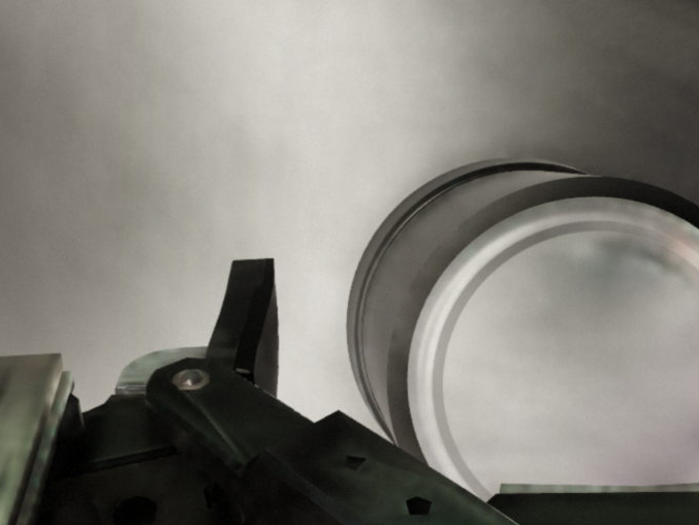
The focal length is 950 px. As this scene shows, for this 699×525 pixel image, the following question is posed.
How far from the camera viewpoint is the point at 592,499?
9.8cm

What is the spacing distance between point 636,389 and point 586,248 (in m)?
0.022

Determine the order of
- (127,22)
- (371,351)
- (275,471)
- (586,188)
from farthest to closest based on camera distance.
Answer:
(127,22)
(371,351)
(586,188)
(275,471)

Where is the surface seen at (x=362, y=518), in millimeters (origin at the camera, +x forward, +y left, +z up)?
(84, -1, -23)

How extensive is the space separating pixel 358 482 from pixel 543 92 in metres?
0.141

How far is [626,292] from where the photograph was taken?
0.140 meters

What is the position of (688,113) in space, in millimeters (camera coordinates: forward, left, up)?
(211, -75, 33)

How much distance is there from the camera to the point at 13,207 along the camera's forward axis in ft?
0.693

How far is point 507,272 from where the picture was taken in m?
0.140

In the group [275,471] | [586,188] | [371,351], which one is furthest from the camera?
[371,351]

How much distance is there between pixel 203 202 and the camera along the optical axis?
21.1cm

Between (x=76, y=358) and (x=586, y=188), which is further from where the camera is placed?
(x=76, y=358)

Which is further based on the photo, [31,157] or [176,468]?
[31,157]

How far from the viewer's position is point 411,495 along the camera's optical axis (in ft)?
0.286

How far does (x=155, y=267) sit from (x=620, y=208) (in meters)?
0.111

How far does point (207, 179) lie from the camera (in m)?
0.211

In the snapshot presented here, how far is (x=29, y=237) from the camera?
0.212 meters

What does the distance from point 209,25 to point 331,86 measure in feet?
0.099

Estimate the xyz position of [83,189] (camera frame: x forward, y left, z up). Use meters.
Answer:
(0.211, 0.059, 0.016)

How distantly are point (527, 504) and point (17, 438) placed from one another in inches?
2.08

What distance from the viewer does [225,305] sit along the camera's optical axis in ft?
0.457

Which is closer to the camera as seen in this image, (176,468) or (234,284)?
(176,468)

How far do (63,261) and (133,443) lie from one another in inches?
4.30
